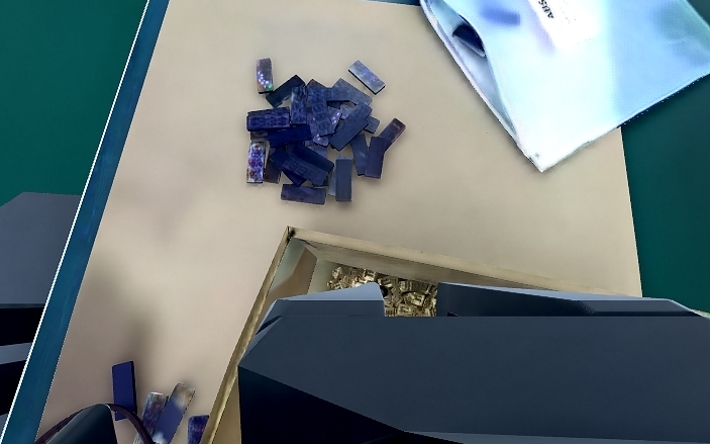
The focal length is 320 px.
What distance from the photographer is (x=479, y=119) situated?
0.704 ft

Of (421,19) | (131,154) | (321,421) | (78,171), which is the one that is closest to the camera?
(321,421)

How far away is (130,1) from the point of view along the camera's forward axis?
1.15m

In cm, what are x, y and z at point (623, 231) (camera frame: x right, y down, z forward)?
(16.6, 0.6, 19.4)

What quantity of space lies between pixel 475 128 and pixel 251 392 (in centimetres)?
21.5

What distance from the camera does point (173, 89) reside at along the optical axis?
217 mm

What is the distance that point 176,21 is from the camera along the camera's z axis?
0.758ft

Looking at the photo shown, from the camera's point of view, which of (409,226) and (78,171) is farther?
(78,171)

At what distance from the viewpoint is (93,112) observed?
103.4 cm

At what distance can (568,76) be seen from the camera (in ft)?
0.70

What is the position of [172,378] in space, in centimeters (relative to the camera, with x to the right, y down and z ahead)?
(-10.0, 8.6, 17.2)

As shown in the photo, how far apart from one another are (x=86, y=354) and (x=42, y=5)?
160.9 centimetres

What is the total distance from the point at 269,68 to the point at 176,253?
0.14m

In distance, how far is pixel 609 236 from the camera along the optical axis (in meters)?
0.19

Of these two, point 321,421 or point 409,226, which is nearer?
point 321,421

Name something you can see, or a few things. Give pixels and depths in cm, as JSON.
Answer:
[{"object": "dark rectangular block", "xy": [343, 185], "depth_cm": 19.6}, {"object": "flat rectangular block", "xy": [175, 416], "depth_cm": 16.5}]

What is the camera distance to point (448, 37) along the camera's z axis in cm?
22.4

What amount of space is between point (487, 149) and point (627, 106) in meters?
0.10
